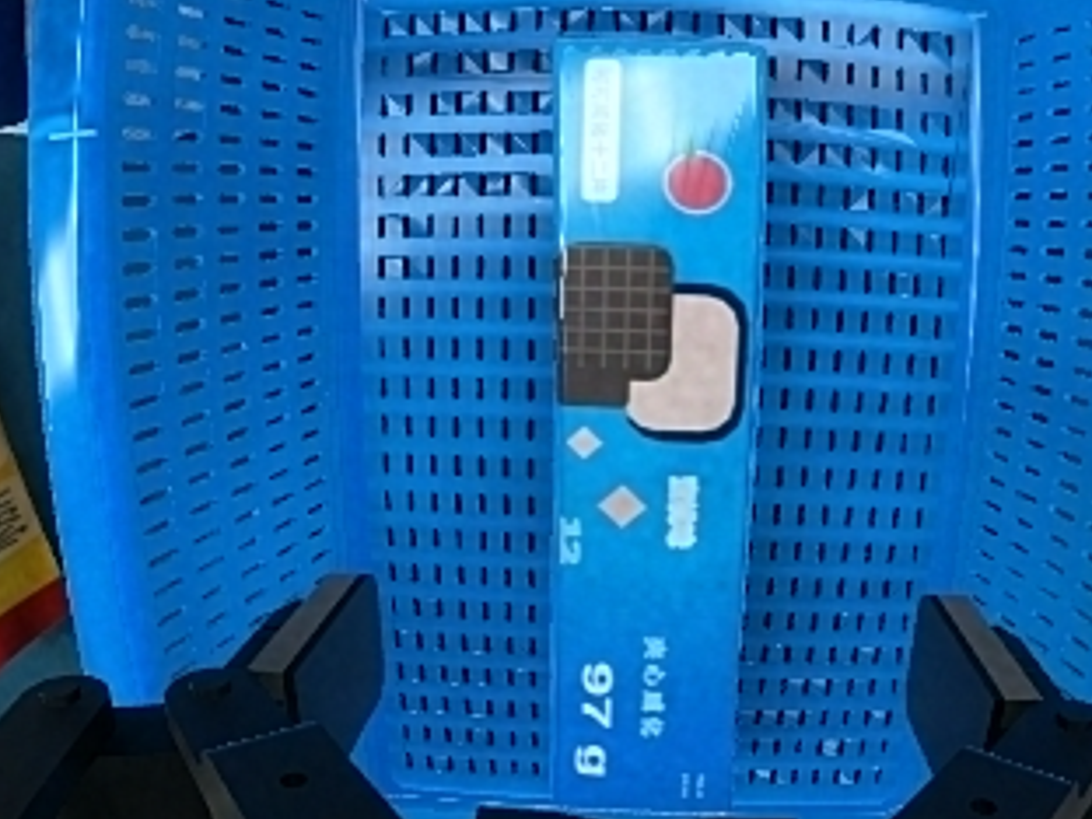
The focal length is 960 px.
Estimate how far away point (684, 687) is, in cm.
25.9
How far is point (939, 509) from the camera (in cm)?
29.0
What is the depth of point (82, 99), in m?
0.164
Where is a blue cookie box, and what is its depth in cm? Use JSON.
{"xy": [649, 740], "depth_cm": 26.3}
